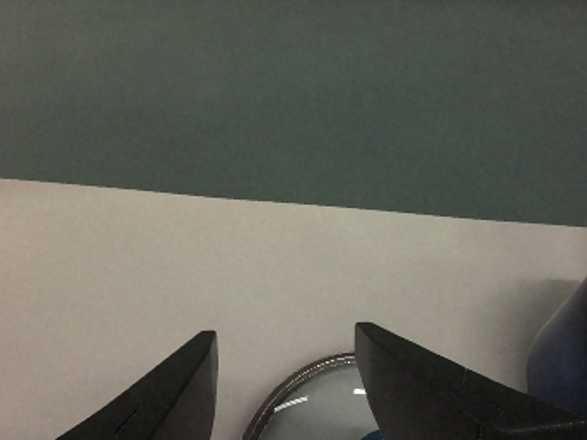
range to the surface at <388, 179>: 156 cm
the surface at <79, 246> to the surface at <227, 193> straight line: 116 cm
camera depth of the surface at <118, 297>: 28 cm
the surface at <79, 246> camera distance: 31 cm
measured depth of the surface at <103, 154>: 160 cm
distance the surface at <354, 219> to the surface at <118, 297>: 21 cm
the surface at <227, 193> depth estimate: 146 cm
